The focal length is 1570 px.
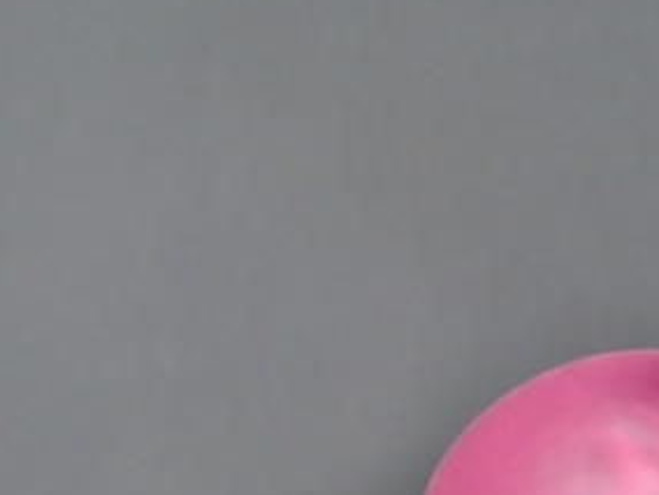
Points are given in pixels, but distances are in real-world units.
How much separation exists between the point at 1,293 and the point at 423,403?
0.081m

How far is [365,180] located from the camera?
30.2 centimetres

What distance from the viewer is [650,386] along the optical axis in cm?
22.6

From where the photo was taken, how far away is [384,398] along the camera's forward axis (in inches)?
11.25

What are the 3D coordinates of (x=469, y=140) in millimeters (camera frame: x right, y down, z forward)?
(27, -21, 304)

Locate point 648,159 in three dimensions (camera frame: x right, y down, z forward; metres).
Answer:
(0.062, -0.017, 0.303)

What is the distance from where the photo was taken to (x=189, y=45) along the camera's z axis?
0.313m

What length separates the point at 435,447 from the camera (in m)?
0.282

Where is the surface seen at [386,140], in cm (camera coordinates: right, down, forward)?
(1.1, -2.1, 30.5)

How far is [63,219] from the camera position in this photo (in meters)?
0.299

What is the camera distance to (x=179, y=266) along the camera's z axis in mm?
296

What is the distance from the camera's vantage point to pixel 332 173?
30.2 centimetres

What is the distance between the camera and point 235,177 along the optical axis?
11.89 inches

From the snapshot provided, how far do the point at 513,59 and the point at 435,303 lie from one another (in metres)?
0.054
